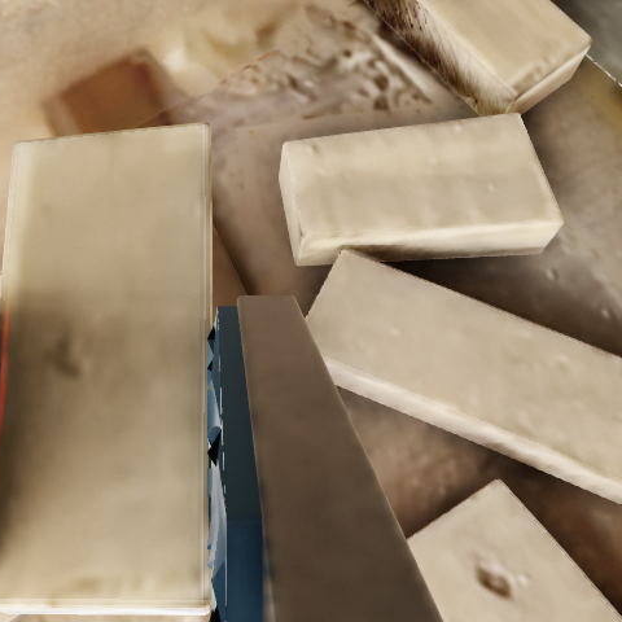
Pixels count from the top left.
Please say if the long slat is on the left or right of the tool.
right
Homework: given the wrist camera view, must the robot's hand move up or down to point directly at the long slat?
down
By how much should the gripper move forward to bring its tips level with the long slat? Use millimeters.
around 51 millimeters
